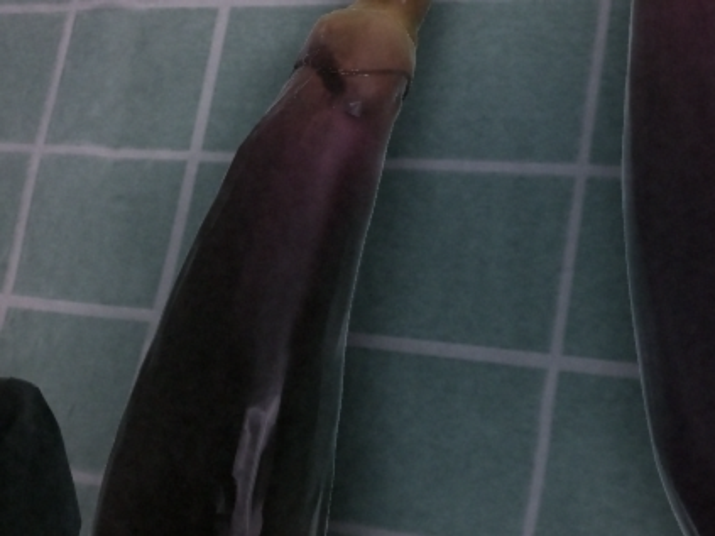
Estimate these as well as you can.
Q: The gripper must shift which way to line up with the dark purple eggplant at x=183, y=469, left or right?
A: left
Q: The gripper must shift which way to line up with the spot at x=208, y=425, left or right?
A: left
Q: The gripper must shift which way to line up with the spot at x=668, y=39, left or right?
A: right
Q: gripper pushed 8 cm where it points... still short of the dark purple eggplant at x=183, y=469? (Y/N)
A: N
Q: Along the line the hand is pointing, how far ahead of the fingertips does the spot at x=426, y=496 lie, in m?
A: The spot at x=426, y=496 is 0.065 m ahead.
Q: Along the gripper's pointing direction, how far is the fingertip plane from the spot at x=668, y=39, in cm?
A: 8.4 cm in the pointing direction.
